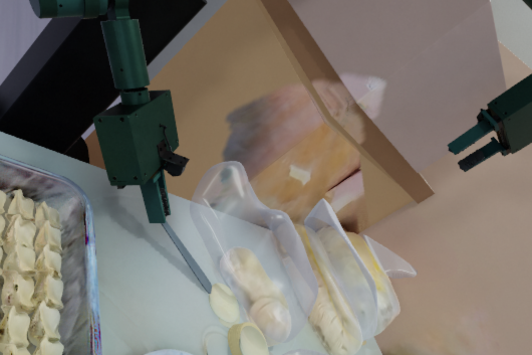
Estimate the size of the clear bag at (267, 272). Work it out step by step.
Physical size ≈ 34.4 cm
Edge pixels: (212, 167), (299, 331)
Size in pixels = √((299 - 212)² + (331 - 167)²) = 186 px
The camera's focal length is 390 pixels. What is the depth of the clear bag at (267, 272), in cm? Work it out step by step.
Distance = focal length · physical size / size in pixels = 390 · 34.4 / 186 = 72.1 cm
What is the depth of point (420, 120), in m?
0.764
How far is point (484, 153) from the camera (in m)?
0.768
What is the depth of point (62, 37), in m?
0.679
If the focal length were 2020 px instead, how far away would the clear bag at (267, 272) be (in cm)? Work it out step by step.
Distance = focal length · physical size / size in pixels = 2020 · 34.4 / 186 = 373.6 cm
